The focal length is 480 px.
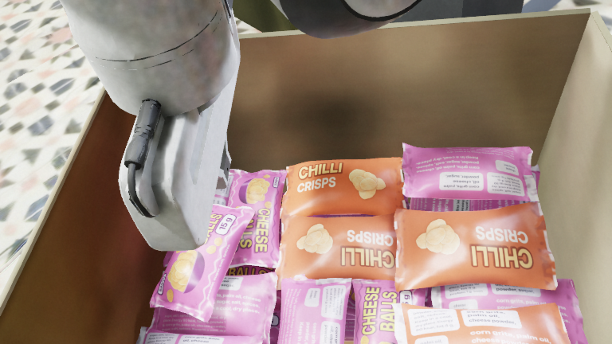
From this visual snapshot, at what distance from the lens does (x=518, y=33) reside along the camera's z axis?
0.427m

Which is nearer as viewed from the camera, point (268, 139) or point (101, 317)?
point (101, 317)

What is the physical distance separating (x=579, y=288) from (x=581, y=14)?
0.247 meters

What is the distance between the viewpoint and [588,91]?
1.370ft

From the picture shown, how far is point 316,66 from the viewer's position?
48.0 centimetres

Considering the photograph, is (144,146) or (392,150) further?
(392,150)

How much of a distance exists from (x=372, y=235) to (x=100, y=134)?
0.287 metres

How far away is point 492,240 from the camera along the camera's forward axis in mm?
453

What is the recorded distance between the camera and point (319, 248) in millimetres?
508

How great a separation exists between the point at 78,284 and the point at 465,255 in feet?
1.132

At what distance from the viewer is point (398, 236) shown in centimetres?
49.6

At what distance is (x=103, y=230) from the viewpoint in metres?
0.439

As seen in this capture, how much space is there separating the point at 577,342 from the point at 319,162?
1.050 feet

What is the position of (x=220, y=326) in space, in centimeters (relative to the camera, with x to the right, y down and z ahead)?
(-8.5, 15.4, 47.7)

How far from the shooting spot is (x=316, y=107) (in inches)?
20.74

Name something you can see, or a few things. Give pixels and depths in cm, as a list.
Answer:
- pink packet (185, 291): 47.3 cm
- orange packet (445, 239): 46.5 cm

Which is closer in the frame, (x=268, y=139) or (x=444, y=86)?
(x=444, y=86)

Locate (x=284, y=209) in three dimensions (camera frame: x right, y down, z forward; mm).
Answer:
(-26, 44, 563)
